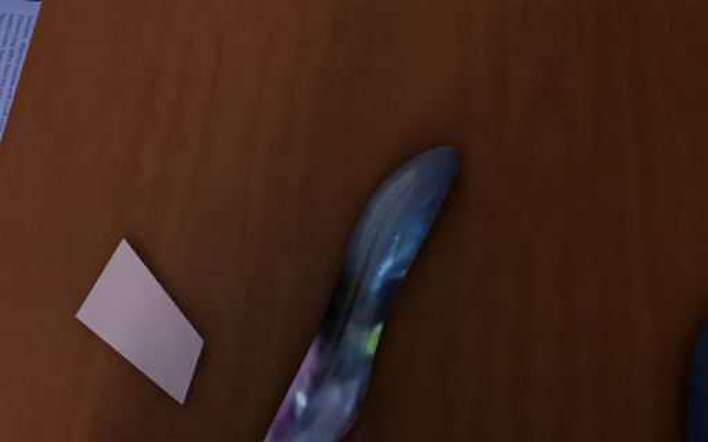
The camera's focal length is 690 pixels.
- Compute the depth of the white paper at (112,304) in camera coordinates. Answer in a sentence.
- Looking through the camera, the white paper at (112,304) is about 37.6 cm away.
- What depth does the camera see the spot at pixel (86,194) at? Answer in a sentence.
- The depth of the spot at pixel (86,194) is 39.8 cm.
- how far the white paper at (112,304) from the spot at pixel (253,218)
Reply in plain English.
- Straight-line distance, the white paper at (112,304) to the spot at pixel (253,218): 8.9 cm.
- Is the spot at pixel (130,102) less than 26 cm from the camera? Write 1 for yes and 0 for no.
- 0
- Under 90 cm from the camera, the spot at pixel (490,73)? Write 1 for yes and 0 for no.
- 1
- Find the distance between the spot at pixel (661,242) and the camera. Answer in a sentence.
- The camera is separated from the spot at pixel (661,242) by 39.5 cm.
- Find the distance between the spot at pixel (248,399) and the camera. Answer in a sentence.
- In this image, the depth of the spot at pixel (248,399) is roughly 36.4 cm.
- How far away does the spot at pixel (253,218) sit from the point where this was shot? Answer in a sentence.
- From where the picture was taken, the spot at pixel (253,218) is about 39.5 cm away.
